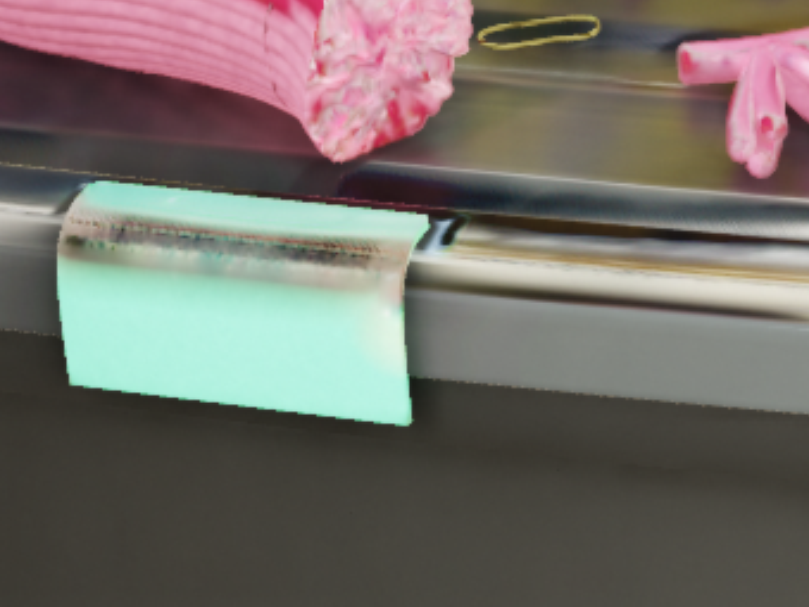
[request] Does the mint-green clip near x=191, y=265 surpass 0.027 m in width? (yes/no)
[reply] yes
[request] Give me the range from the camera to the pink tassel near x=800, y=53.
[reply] Estimated at 1.26 m.
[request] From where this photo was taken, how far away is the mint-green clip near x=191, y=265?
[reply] I'd say 1.20 m.
